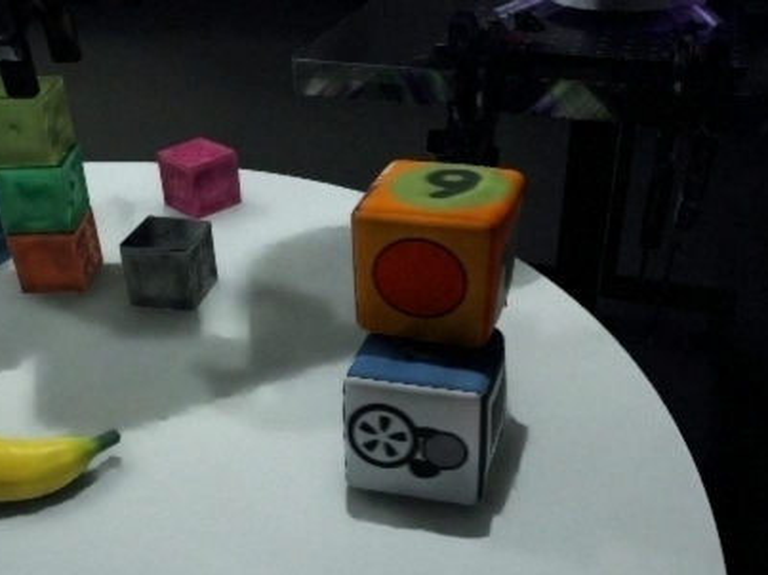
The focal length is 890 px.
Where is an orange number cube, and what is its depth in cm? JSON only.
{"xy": [431, 269], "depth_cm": 46.5}
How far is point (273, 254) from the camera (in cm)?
76.9
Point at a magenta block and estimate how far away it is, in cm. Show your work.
Location: (189, 168)
Edge pixels: (162, 184), (237, 171)
Span in the image = √((237 - 162)² + (184 - 171)²) = 76 px
Physical span ≈ 7.4 cm
Distance = focal length · physical span / span in the image = 890 · 7.4 / 76 = 86.7 cm
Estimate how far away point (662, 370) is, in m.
1.875
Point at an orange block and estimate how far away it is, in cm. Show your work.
Location: (35, 256)
Edge pixels: (15, 269), (100, 244)
Span in the image = √((100 - 15)² + (269 - 244)²) = 89 px
Physical span ≈ 7.4 cm
Distance = focal length · physical span / span in the image = 890 · 7.4 / 89 = 74.0 cm
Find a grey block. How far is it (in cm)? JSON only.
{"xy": [157, 257], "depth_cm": 67.1}
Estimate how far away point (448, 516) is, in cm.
49.5
